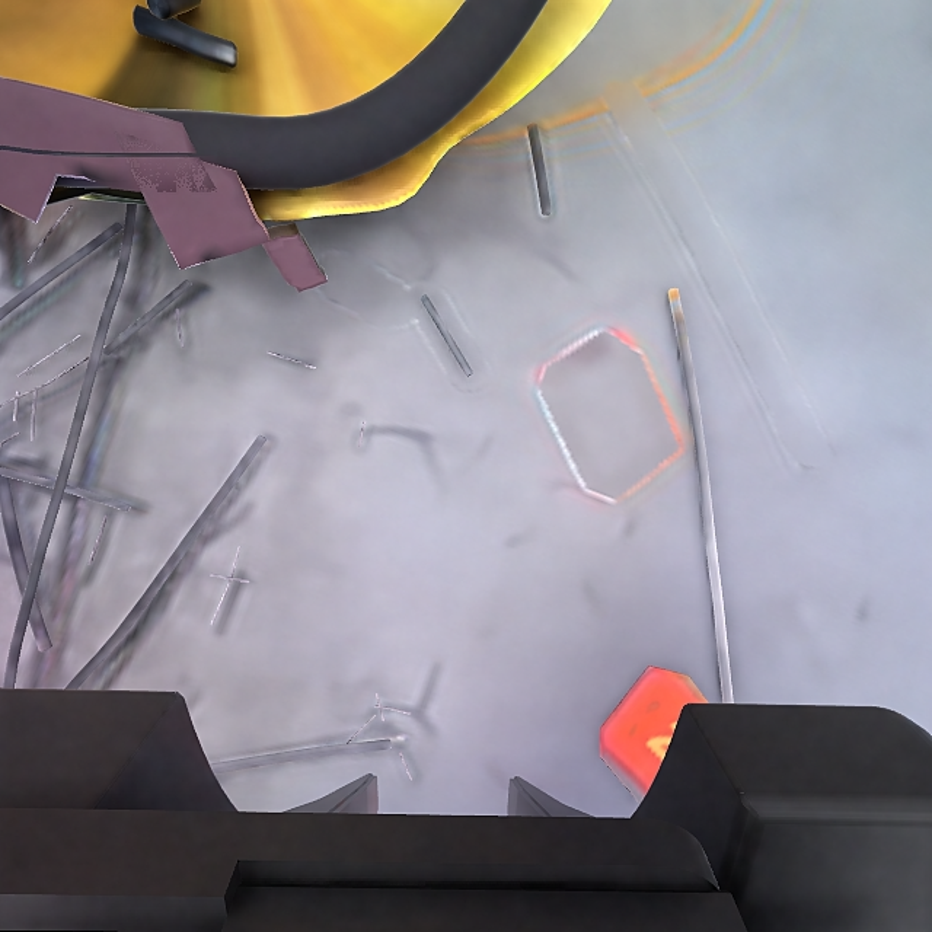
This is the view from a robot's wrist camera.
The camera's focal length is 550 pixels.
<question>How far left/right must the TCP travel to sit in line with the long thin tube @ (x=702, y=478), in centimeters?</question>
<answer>Probably 12.1 centimeters right.</answer>
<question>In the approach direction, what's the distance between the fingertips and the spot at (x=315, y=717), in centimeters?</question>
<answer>7.0 centimeters ahead.</answer>
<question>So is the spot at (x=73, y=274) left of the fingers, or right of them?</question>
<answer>Pretty sure it's left.</answer>
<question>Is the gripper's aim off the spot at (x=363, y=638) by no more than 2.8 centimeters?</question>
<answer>no</answer>
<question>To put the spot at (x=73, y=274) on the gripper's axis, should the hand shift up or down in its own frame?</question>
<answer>In the gripper's frame, the vertical direction toward the spot at (x=73, y=274) is up.</answer>
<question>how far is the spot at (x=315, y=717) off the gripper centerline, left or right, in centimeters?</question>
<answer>5.5 centimeters left to line up with the spot at (x=315, y=717).</answer>
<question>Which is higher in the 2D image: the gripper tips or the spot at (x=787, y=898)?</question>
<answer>The gripper tips are higher in the 2D image.</answer>
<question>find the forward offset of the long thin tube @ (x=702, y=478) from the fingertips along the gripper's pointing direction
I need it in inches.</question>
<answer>Around 5.6 inches to go.</answer>
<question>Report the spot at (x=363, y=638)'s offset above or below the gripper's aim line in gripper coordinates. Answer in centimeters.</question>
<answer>The up/down offset of the spot at (x=363, y=638) from the tool axis, in the gripper's own frame, is 1.9 centimeters down.</answer>
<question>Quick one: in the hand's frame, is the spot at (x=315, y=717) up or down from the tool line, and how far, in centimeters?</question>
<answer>For the arm to point straight at the spot at (x=315, y=717), its up/down shift in the end effector's frame is 4.5 centimeters down.</answer>
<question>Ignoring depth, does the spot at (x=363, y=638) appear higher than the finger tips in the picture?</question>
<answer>Yes.</answer>
